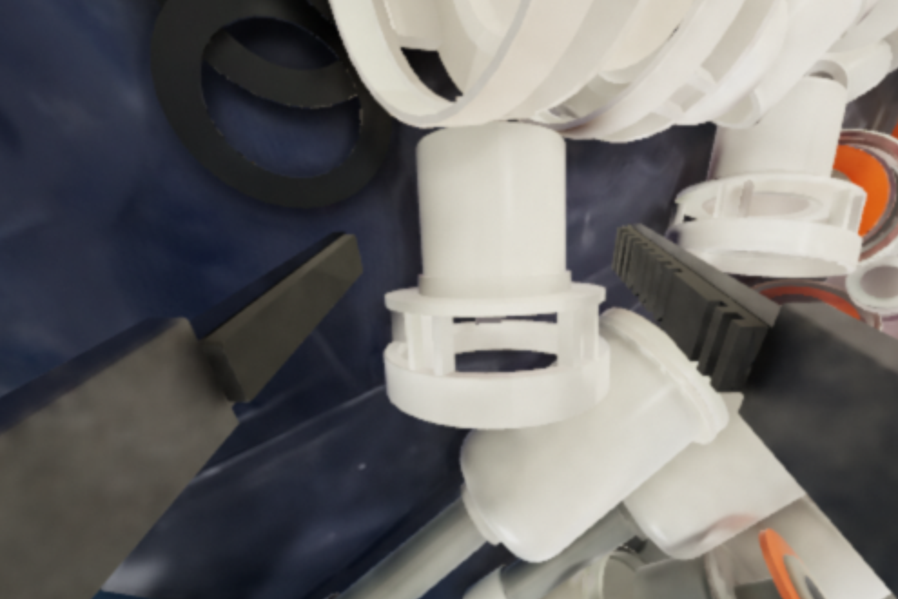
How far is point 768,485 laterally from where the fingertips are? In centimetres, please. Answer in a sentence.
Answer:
Centering the tool tip on point 768,485 calls for a sideways translation of 14.9 centimeters right.
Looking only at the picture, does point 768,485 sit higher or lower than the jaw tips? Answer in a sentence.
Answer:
In the picture, point 768,485 appears lower than the jaw tips.
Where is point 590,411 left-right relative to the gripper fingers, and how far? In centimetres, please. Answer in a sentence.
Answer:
The left/right gap between the gripper fingers and point 590,411 measures 4.6 centimeters right.
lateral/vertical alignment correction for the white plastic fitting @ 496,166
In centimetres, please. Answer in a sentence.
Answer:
For the TCP to aim directly at the white plastic fitting @ 496,166, the required in-plane correction is 0.3 centimeters right and 2.1 centimeters up.
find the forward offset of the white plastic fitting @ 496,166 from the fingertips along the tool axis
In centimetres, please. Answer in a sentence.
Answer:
The white plastic fitting @ 496,166 lies ahead of the gripper tips, along the gripper axis, by 1.1 centimeters.
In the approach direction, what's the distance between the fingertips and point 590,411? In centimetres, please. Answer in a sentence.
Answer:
For the fingertips to be even with point 590,411, the arm must advance 2.1 centimeters.
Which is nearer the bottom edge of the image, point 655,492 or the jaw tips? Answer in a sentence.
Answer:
Point 655,492 is nearer the bottom of the image than the jaw tips.
